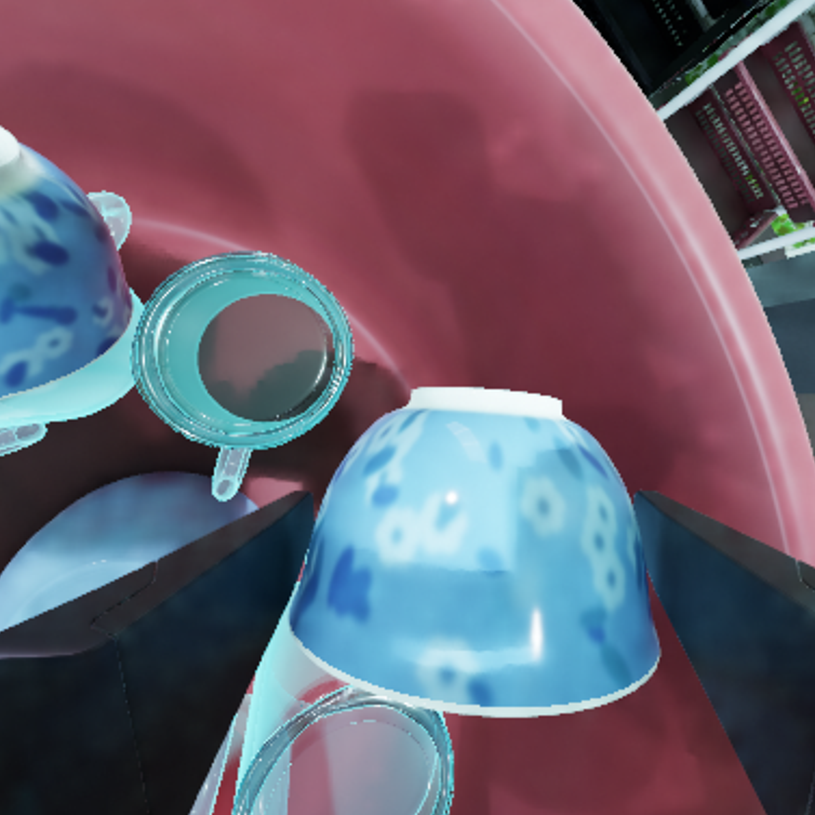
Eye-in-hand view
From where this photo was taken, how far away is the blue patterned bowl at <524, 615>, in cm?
6.7 centimeters
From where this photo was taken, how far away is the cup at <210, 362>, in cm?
13.0 centimeters
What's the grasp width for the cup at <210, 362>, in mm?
59 millimeters
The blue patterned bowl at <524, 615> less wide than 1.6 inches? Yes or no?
no
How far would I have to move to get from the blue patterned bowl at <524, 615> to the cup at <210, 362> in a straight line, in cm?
11.2 centimeters
